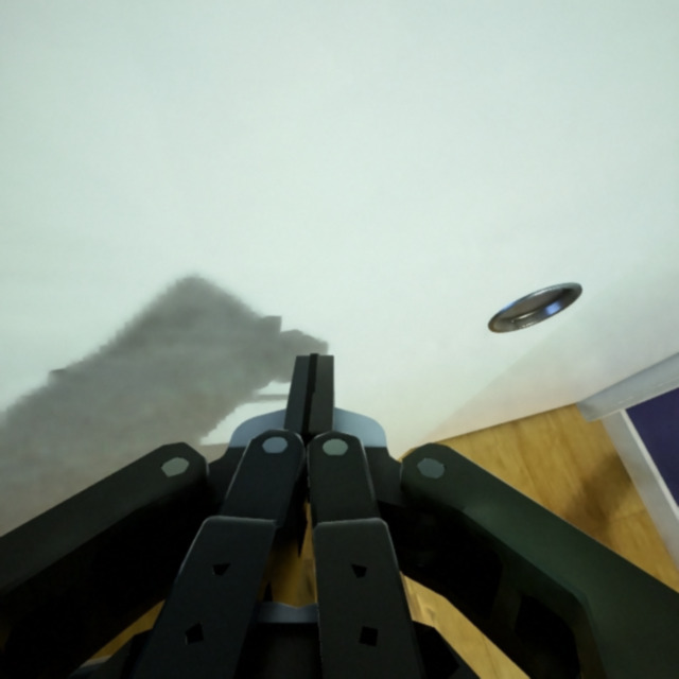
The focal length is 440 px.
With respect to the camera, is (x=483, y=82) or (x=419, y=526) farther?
(x=483, y=82)

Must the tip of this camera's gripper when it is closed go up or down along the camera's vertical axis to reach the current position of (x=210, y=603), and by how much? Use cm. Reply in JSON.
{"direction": "down", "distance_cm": 2.1}

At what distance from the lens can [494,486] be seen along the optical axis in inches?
3.15

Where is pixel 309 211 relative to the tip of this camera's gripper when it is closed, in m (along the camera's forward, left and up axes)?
(0.009, 0.003, 0.055)

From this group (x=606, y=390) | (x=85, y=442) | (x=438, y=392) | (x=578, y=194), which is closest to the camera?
(x=578, y=194)

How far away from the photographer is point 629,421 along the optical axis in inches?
45.79

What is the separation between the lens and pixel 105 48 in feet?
0.280

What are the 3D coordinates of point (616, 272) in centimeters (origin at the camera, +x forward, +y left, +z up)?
(27.4, -17.2, 4.2)

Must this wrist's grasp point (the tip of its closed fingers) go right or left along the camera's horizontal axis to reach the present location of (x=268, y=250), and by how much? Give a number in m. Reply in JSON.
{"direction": "left", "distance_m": 0.018}

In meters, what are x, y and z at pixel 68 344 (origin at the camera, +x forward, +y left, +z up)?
(0.176, 0.108, -0.002)

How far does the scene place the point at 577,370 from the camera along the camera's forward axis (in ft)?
2.605

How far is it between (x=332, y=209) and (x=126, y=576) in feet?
0.377

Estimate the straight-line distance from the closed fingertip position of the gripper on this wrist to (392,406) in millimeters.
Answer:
320

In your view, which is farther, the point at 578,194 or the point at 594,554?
the point at 578,194

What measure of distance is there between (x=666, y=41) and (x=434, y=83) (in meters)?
0.069

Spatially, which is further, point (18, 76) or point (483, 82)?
point (483, 82)

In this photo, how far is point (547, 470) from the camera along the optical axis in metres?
1.185

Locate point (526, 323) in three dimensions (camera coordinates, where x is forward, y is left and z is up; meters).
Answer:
(0.318, -0.135, 0.012)

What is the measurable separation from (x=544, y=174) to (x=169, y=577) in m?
0.170

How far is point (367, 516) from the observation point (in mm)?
74

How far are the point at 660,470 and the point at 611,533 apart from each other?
0.658 ft

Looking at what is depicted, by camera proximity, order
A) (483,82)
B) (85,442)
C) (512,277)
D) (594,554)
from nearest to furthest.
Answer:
1. (594,554)
2. (483,82)
3. (512,277)
4. (85,442)

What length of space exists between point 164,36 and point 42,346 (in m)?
0.134

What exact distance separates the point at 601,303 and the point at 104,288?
0.475 meters

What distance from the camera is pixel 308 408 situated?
105 millimetres

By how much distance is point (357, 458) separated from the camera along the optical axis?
0.285ft

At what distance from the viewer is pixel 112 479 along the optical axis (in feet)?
0.268
